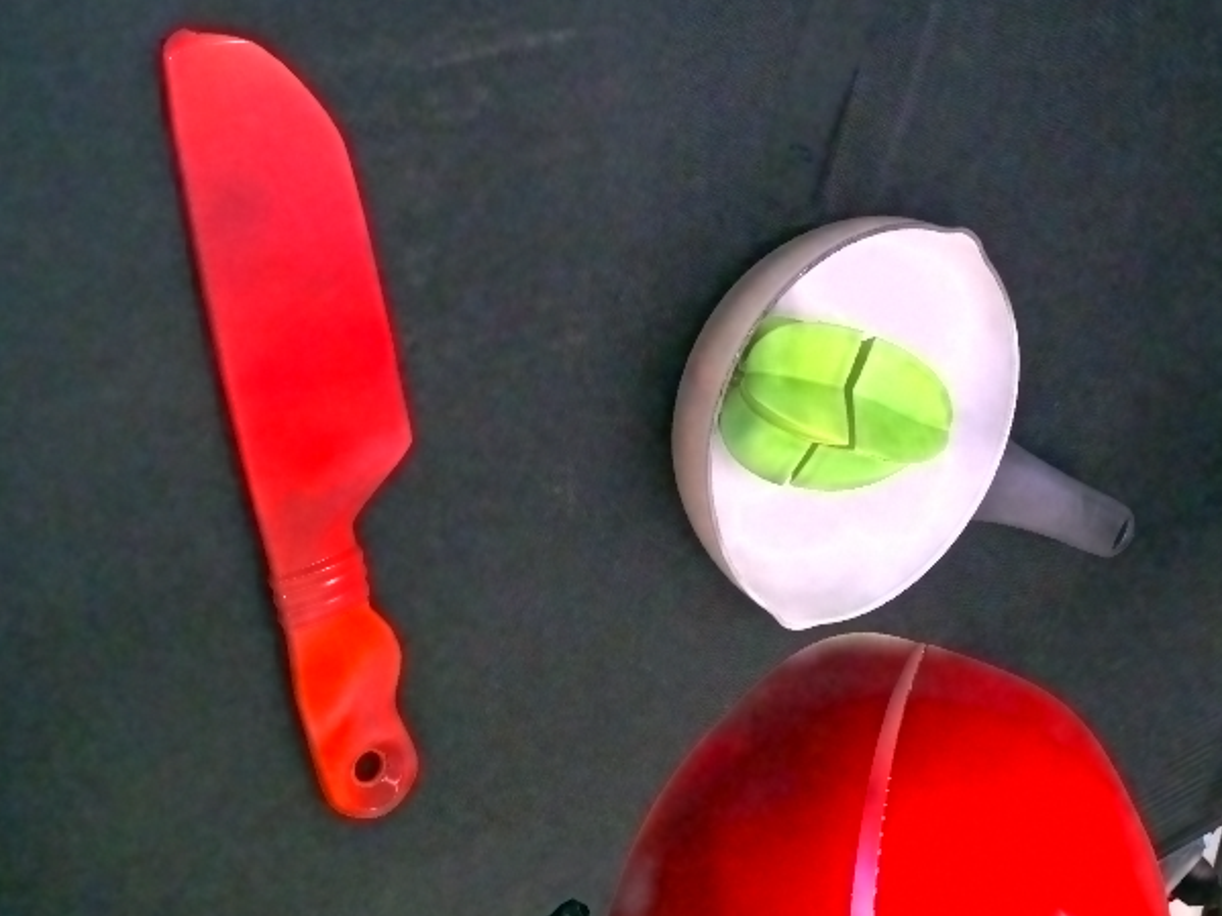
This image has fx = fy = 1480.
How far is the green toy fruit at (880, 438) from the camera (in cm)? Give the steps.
Real size ~ 4.4 cm
Opposite edges: (853, 489), (922, 360)
Size in the image = sqrt((922 - 853)**2 + (489 - 360)**2) = 146 px
Depth = focal length * real size / size in the image = 1480 * 4.4 / 146 = 44.6 cm
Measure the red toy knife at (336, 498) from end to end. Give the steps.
Real size ~ 19.4 cm
Opposite edges: (237, 37), (401, 801)
Size in the image = sqrt((401 - 237)**2 + (801 - 37)**2) = 781 px
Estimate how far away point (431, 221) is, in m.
0.35
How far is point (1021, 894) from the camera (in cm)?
11.7
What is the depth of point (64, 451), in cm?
31.3
